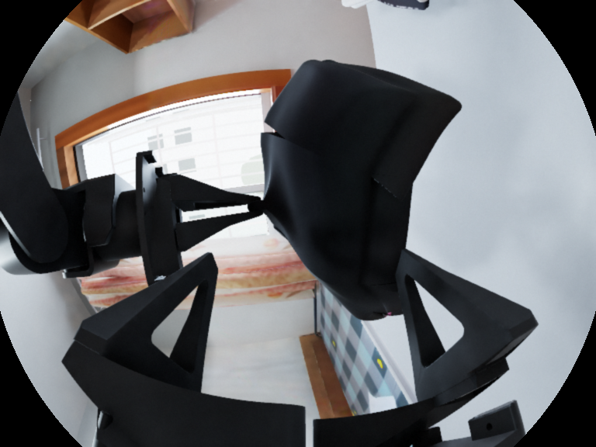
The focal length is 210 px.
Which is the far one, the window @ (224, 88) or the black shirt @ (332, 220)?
the window
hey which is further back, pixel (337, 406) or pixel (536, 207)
pixel (337, 406)
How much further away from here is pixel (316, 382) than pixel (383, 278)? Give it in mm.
1101 millimeters
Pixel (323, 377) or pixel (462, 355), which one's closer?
pixel (462, 355)
